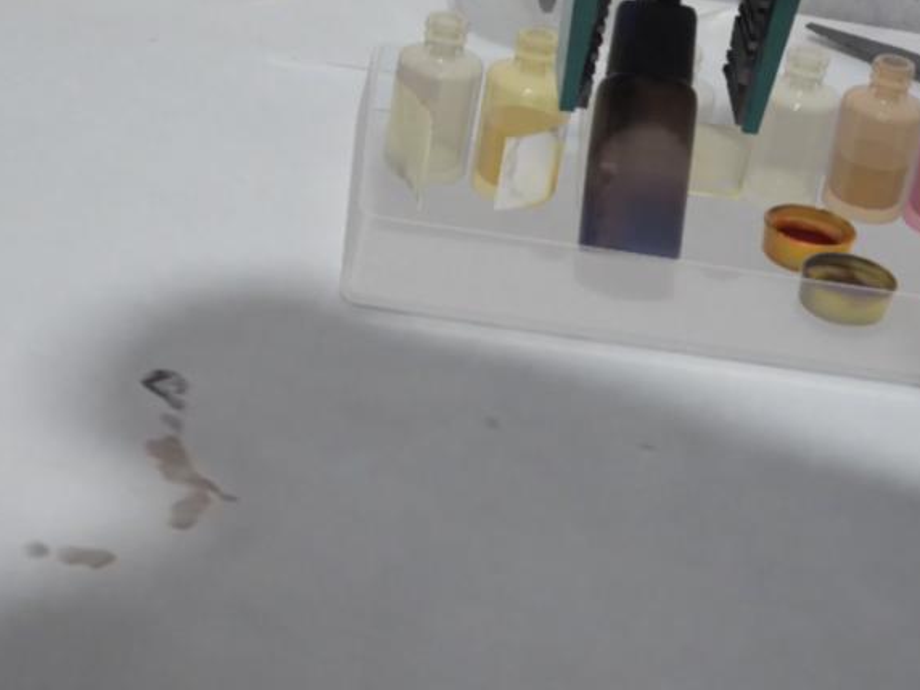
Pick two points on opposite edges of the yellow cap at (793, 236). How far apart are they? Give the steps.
Real span: about 2.6 cm
Endpoints: (762, 230), (852, 248)
Apparent span = sqrt((852 - 762)^2 + (248 - 230)^2) = 92 px
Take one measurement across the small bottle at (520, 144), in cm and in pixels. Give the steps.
Real span: about 5.2 cm
Endpoints: (510, 208), (539, 27)
Apparent span = sqrt((539 - 510)^2 + (208 - 27)^2) = 183 px
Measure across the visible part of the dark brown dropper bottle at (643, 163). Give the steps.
Real span: about 2.9 cm
Endpoints: (587, 157), (691, 169)
Apparent span = sqrt((691 - 587)^2 + (169 - 157)^2) = 105 px
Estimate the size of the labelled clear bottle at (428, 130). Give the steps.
Real span: about 5.5 cm
Endpoints: (416, 197), (450, 11)
Apparent span = sqrt((450 - 416)^2 + (197 - 11)^2) = 189 px
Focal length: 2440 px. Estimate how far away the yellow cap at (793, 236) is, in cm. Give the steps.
Depth = focal length * real span / apparent span = 2440 * 2.6 / 92 = 69.0 cm
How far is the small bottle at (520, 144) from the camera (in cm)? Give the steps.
Depth = focal length * real span / apparent span = 2440 * 5.2 / 183 = 69.3 cm
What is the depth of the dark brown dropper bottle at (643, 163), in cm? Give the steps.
Depth = focal length * real span / apparent span = 2440 * 2.9 / 105 = 67.4 cm
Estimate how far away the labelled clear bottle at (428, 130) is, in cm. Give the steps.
Depth = focal length * real span / apparent span = 2440 * 5.5 / 189 = 71.0 cm
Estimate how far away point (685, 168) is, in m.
0.665
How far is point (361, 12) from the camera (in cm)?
83.0
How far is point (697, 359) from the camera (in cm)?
64.4
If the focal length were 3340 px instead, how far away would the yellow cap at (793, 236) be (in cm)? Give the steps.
Depth = focal length * real span / apparent span = 3340 * 2.6 / 92 = 94.4 cm
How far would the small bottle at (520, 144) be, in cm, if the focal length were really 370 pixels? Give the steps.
Depth = focal length * real span / apparent span = 370 * 5.2 / 183 = 10.5 cm
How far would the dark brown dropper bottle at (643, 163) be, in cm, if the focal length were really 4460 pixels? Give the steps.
Depth = focal length * real span / apparent span = 4460 * 2.9 / 105 = 123.2 cm
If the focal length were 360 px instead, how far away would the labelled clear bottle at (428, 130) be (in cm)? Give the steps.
Depth = focal length * real span / apparent span = 360 * 5.5 / 189 = 10.5 cm
